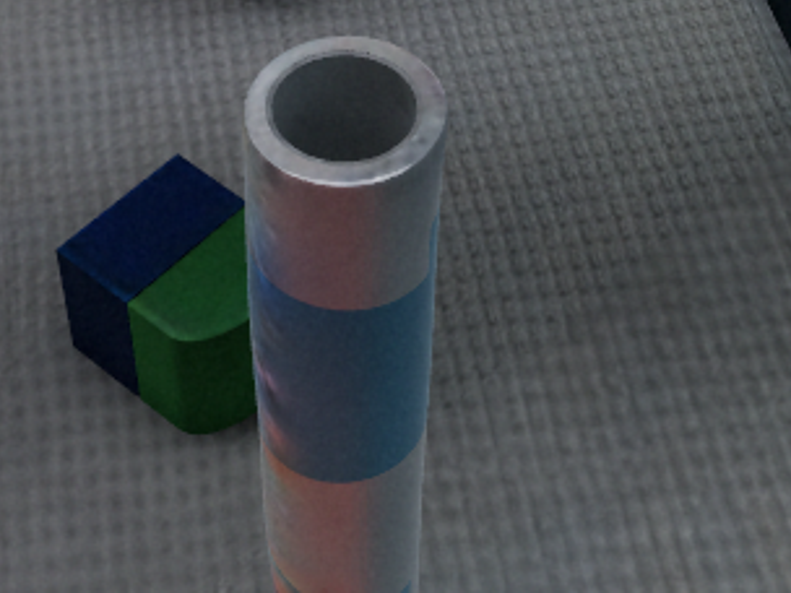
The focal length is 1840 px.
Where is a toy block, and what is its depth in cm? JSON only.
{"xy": [154, 243], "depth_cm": 68.6}
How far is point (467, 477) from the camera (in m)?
0.690
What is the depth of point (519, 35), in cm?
85.3
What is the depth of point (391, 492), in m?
0.497
